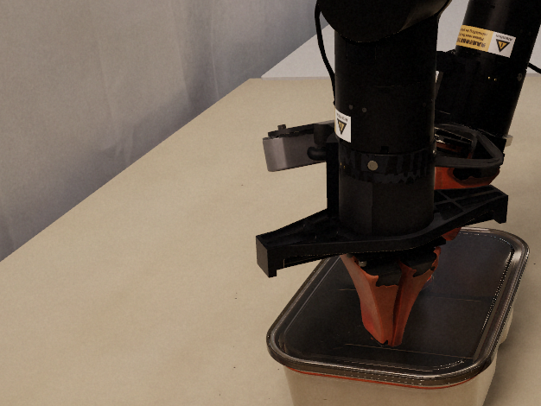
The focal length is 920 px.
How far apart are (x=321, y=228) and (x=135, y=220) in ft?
1.681

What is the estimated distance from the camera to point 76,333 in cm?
79.9

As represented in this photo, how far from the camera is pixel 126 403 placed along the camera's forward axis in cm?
68.9

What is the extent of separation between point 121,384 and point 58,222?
37.7 centimetres

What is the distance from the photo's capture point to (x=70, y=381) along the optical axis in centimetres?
72.8

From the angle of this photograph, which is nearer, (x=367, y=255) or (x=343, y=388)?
(x=367, y=255)

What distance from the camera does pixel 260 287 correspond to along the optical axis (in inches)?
33.09

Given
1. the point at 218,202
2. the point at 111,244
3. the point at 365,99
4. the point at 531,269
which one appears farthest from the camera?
the point at 218,202

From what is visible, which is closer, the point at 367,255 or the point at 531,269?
the point at 367,255

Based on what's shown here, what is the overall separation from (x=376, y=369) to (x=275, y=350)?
74 mm

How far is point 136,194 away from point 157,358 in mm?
390

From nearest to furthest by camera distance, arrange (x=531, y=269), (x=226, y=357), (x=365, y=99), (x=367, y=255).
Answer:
1. (x=365, y=99)
2. (x=367, y=255)
3. (x=226, y=357)
4. (x=531, y=269)

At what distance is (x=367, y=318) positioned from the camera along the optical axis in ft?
1.947

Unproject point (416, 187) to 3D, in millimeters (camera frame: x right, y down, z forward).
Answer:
(84, -9, 526)

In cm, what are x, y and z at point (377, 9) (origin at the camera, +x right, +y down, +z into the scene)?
(5.5, -9.9, 47.3)

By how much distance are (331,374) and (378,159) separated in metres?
0.157

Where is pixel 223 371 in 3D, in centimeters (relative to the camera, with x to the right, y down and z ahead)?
(-3.7, 13.2, 71.5)

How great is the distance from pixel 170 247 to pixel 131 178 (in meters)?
0.236

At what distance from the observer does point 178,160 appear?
1.203 meters

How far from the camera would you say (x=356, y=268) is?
21.89 inches

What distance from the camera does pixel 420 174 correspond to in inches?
20.65

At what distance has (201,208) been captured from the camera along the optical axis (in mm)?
1036
